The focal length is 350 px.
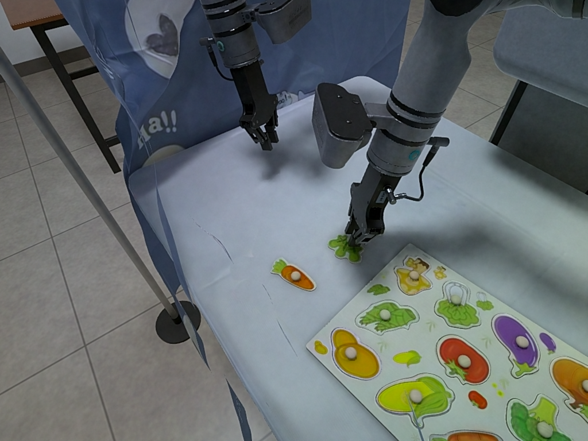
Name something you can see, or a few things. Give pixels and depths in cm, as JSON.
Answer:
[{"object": "vegetable puzzle board", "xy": [469, 403], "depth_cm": 37.6}]

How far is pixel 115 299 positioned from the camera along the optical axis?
4.346 feet

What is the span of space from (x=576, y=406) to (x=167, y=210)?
601 millimetres

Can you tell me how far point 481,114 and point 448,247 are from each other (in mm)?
1848

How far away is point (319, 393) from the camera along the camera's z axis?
0.39 m

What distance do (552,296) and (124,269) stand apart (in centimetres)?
141.1

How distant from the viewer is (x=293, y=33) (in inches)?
17.09

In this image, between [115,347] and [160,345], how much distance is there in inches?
6.24

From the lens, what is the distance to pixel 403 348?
41.8 cm

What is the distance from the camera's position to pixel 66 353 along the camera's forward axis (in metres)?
1.20

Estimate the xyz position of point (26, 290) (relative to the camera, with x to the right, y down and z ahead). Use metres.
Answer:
(-1.056, 0.275, 1.368)

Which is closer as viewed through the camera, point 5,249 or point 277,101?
point 277,101

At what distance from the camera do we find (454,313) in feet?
1.45

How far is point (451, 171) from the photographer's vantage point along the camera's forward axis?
62.5 cm

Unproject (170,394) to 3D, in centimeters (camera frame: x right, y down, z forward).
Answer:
(-39.1, 54.9, 109.7)

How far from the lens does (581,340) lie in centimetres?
42.0

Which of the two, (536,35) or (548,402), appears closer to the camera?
(548,402)

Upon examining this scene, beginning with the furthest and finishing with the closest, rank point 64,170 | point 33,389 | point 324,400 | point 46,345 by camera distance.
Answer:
point 64,170, point 46,345, point 33,389, point 324,400
